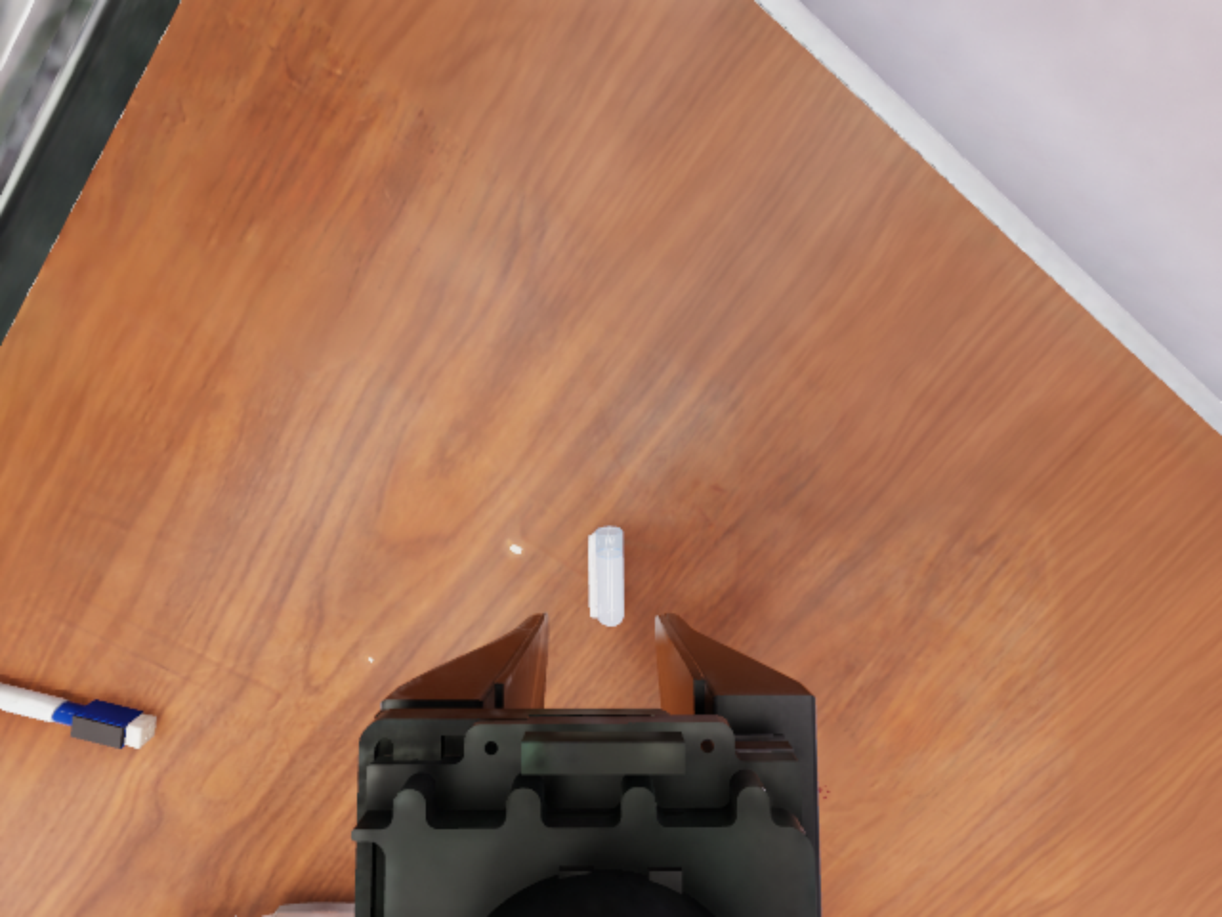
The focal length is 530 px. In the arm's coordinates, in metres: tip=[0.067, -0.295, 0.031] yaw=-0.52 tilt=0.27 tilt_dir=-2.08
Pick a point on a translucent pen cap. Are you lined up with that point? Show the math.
Translucent pen cap: at (610, 547)
Where the gripper would land: (607, 600)
Offset right in the image ≈ 0.001 m
Offset up in the image ≈ 0.024 m
Image right, in the arm's axes = (cos(yaw), sin(yaw)) = (cos(-0.52), sin(-0.52)) = (0.868, -0.497)
Image up, in the arm's axes = (-sin(yaw), cos(yaw)) = (0.497, 0.868)
Move = offset right * image right + offset up * image up = 0.001 * (0.868, -0.497) + 0.024 * (0.497, 0.868) = (0.013, 0.020) m
Target = tip + move = (0.067, -0.295) + (0.013, 0.020) = (0.080, -0.275) m
Distance to move = sqrt(0.013^2 + 0.020^2) = 0.024 m
Lined up (within 0.02 m)? 0.024 >= 0.02, so no
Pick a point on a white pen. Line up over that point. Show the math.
White pen: at (29, 702)
Where the gripper would land: (607, 600)
Offset right in the image ≈ -0.262 m
Offset up in the image ≈ -0.052 m
Image right, in the arm's axes = (cos(yaw), sin(yaw)) = (cos(-0.52), sin(-0.52)) = (0.868, -0.497)
Image up, in the arm's axes = (-sin(yaw), cos(yaw)) = (0.497, 0.868)
Move = offset right * image right + offset up * image up = -0.262 * (0.868, -0.497) + (-0.052) * (0.497, 0.868) = (-0.253, 0.085) m
Target = tip + move = (0.067, -0.295) + (-0.253, 0.085) = (-0.186, -0.210) m
Distance to move = sqrt((-0.253)^2 + 0.085^2) = 0.267 m
Lined up already (within 0.02 m)? 0.267 >= 0.02, so no
